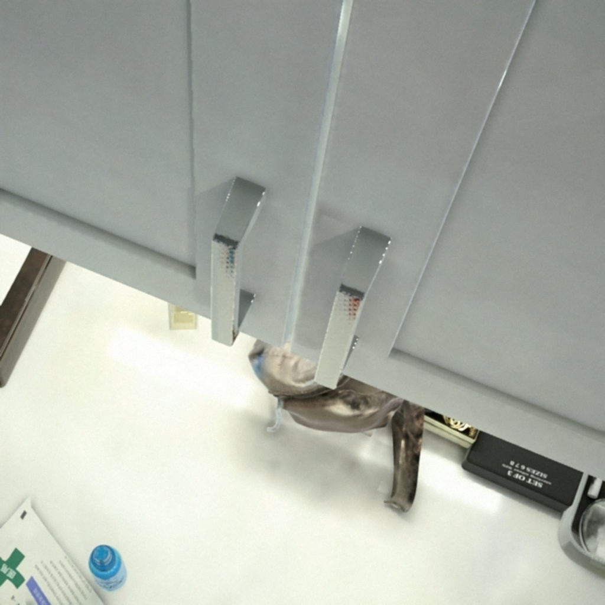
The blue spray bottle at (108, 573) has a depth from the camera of 1.1 m.
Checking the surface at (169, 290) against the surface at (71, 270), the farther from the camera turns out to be the surface at (71, 270).
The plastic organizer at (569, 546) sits 1.2 m from the camera.
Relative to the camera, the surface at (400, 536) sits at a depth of 1.3 m.
